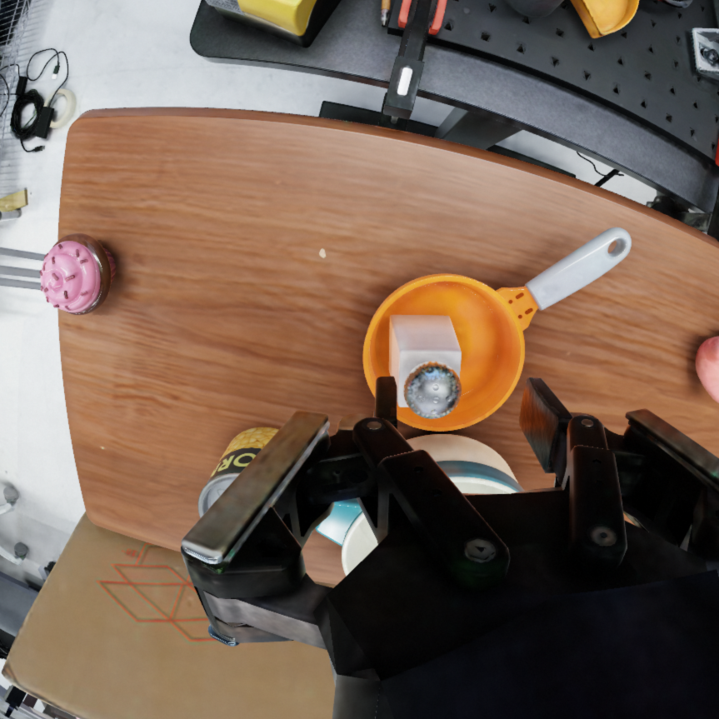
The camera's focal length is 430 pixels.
depth reading for the orange pot seen at (487, 319)	24.3 cm
direct distance the white block seen at (428, 394)–the orange pot seen at (487, 319)	9.1 cm
nearest pick (point (251, 271), the charger seen at (40, 121))	Point (251, 271)
the charger seen at (40, 121) to point (232, 488) straight line	130.2 cm
viewer distance to point (352, 444)	12.2 cm
distance camera to the white block seen at (428, 394)	17.6 cm
est. distance point (50, 599) to point (251, 271)	34.0 cm
measured depth of point (50, 599)	26.8 cm
